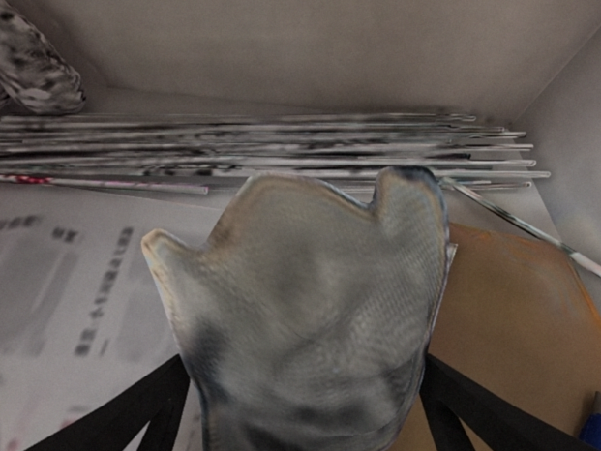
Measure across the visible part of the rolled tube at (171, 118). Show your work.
Real span ≈ 48.9 cm
Edges: (0, 120), (476, 116)
Span in the image = √((476 - 0)² + (120 - 116)²) = 476 px
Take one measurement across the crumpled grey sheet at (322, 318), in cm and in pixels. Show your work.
Real span ≈ 9.7 cm
Edges: (181, 356), (445, 286)
Span in the image = √((445 - 181)² + (356 - 286)²) = 273 px
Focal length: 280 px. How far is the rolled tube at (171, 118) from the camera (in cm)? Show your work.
Depth = focal length × real span / span in the image = 280 × 48.9 / 476 = 28.8 cm
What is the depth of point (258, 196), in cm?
10.4
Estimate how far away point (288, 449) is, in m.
0.090
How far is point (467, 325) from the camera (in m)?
0.206
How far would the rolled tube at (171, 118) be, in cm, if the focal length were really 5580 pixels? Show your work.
Depth = focal length × real span / span in the image = 5580 × 48.9 / 476 = 573.2 cm
